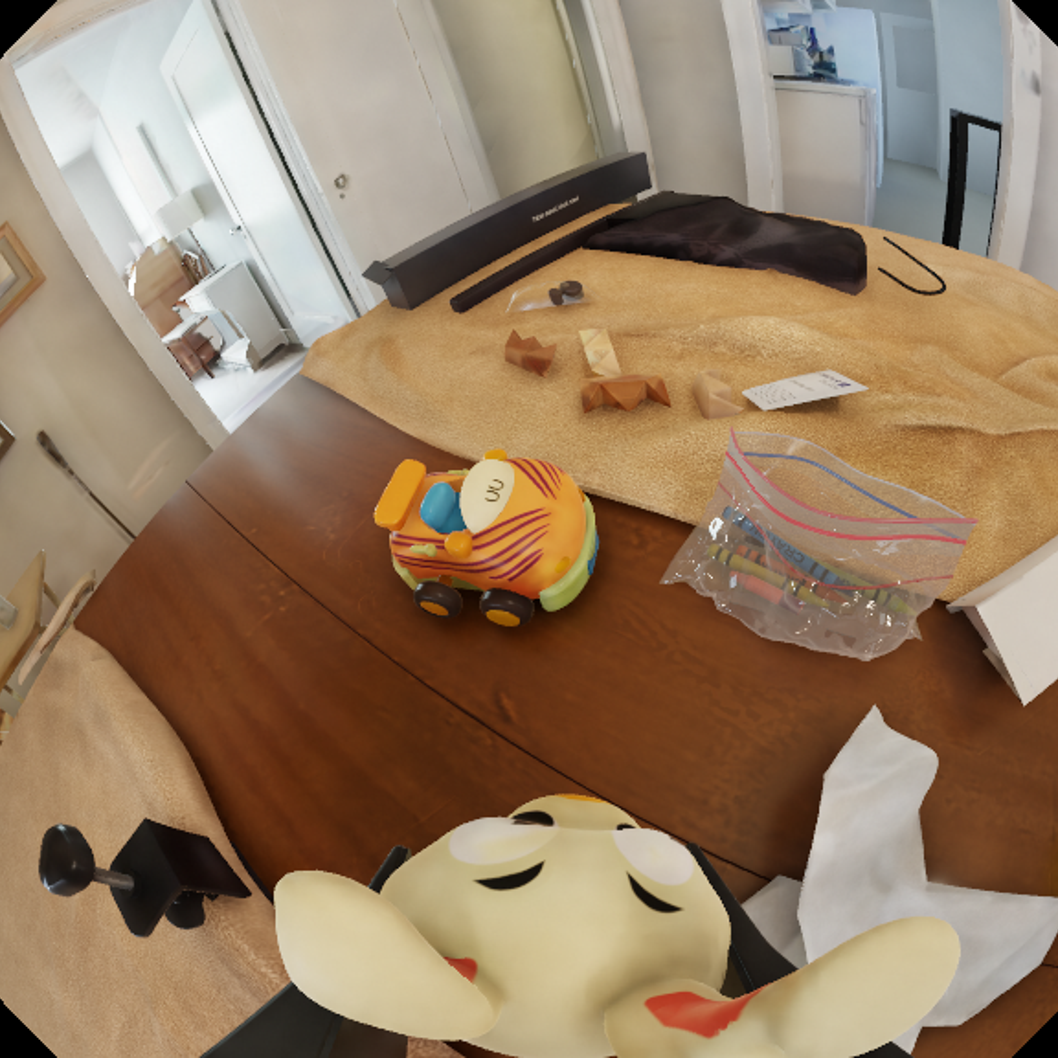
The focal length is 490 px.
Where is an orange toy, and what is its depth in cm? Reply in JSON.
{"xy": [542, 524], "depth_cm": 24.3}
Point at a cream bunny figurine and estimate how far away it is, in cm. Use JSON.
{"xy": [574, 957], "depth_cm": 4.3}
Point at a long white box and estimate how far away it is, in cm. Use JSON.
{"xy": [1057, 614], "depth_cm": 13.8}
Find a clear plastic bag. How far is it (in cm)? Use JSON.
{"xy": [774, 513], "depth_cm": 19.8}
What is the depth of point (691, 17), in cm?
89.7
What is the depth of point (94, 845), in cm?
21.8
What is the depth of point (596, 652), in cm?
25.0
